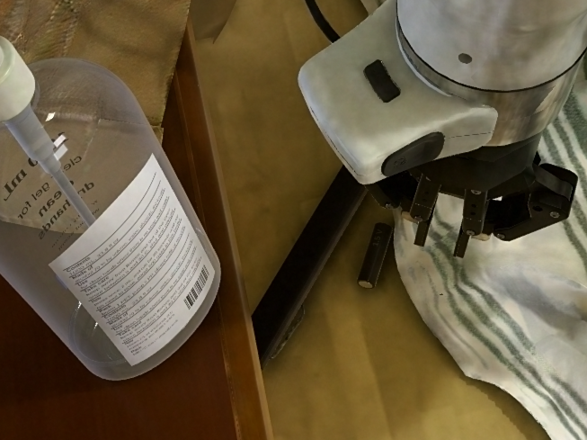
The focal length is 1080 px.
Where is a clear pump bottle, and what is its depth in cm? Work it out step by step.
Pixel: (85, 174)
Edges: (8, 281), (166, 156)
Apparent size = sqrt((166 - 8)^2 + (281 - 156)^2) = 201 px
True size: about 9.5 cm
Depth = focal length * true size / apparent size = 1080 * 9.5 / 201 = 51.0 cm
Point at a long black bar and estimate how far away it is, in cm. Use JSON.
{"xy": [286, 296], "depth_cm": 78.0}
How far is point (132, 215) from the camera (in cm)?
50.6
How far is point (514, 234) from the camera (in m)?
0.637
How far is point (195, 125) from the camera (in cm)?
69.1
